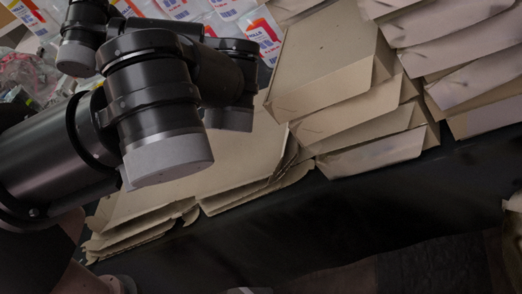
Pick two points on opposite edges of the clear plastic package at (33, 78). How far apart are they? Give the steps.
Real span ≈ 17.2 cm
Endpoints: (2, 59), (52, 89)
Span in the image = sqrt((52 - 2)^2 + (89 - 59)^2) = 58 px
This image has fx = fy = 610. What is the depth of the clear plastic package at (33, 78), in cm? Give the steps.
Distance = focal length * real span / span in the image = 610 * 17.2 / 58 = 180.9 cm
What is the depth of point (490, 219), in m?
1.19
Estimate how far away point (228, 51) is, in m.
0.89
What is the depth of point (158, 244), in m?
1.44
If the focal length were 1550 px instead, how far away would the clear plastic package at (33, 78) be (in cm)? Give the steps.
Distance = focal length * real span / span in the image = 1550 * 17.2 / 58 = 459.7 cm
